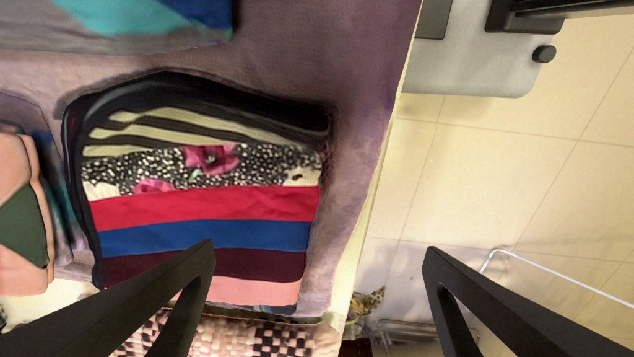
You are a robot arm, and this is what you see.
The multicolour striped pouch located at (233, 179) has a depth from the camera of 24.3 cm.
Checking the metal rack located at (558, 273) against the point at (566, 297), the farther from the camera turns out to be the point at (566, 297).
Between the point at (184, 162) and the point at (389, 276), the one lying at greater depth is the point at (389, 276).
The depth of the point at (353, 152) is 24.5 cm.
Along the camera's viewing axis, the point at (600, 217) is 115.1 cm out.
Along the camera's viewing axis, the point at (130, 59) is 21.4 cm out.
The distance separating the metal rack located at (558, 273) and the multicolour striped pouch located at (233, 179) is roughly 132.5 cm.
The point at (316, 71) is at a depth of 21.4 cm.
